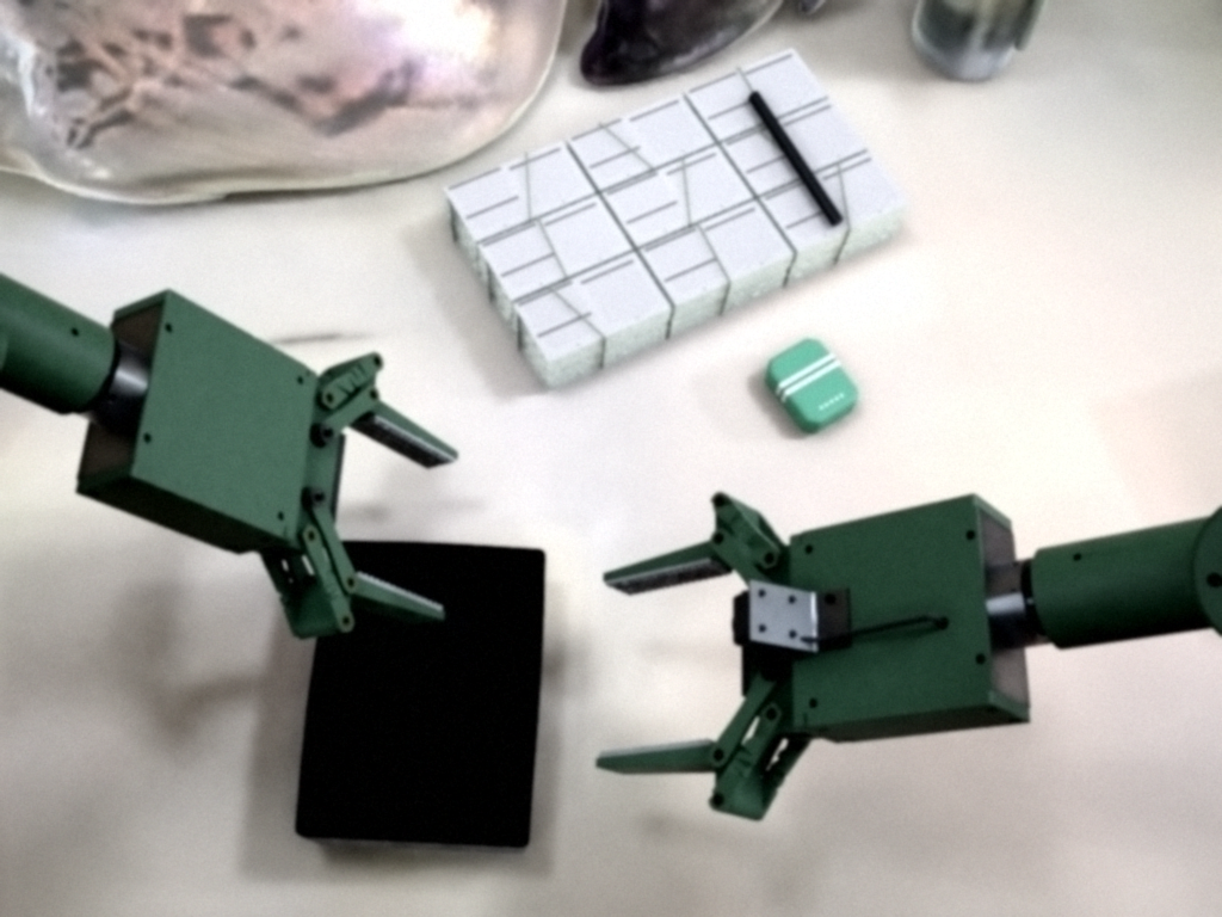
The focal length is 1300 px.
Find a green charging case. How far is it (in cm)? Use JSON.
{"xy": [828, 397], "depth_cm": 81.5}
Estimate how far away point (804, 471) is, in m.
0.816
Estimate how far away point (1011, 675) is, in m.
0.540
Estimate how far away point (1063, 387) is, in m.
0.845
